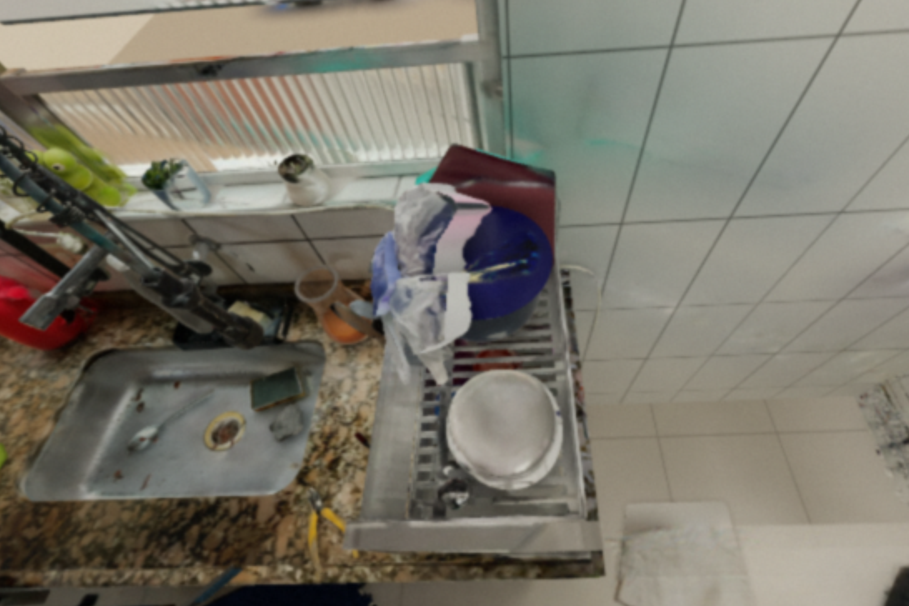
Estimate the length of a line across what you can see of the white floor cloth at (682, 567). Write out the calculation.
Real size ≈ 40.5 cm
Edges: (619, 570), (742, 566)
Size in pixels = √((742 − 619)² + (570 − 566)²) = 123 px
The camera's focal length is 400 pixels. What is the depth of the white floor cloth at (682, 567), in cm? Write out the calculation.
Depth = focal length × real size / size in pixels = 400 × 40.5 / 123 = 131.7 cm
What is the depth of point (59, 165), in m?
0.631
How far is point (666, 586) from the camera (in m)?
1.302
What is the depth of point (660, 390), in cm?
150.3
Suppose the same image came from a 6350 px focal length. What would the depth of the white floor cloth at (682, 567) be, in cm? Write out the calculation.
Depth = focal length × real size / size in pixels = 6350 × 40.5 / 123 = 2090.9 cm
